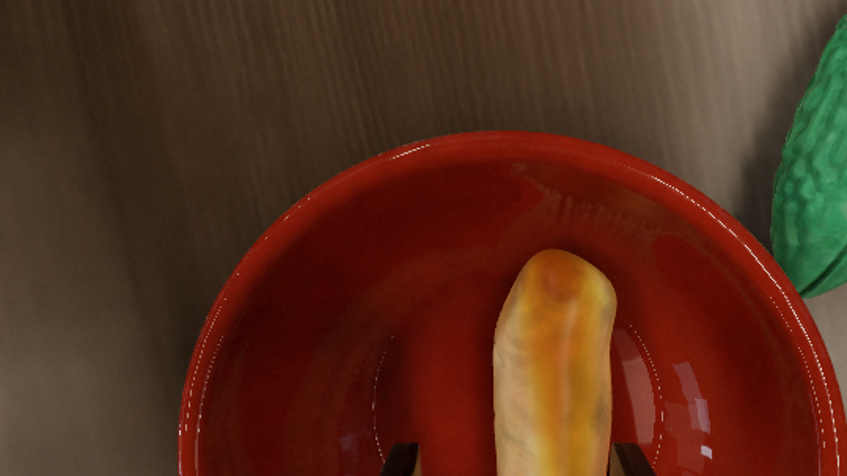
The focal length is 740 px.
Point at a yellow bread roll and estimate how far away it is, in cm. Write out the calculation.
Position in the image: (536, 322)
Edges: (493, 406), (610, 412)
Apparent size = √((610 - 493)² + (412 - 406)²) = 117 px
Real size ≈ 3.2 cm
Distance = focal length · real size / apparent size = 740 · 3.2 / 117 = 20.2 cm
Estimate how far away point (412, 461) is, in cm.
15.0
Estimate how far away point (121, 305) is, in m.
0.238
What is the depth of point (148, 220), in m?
0.235
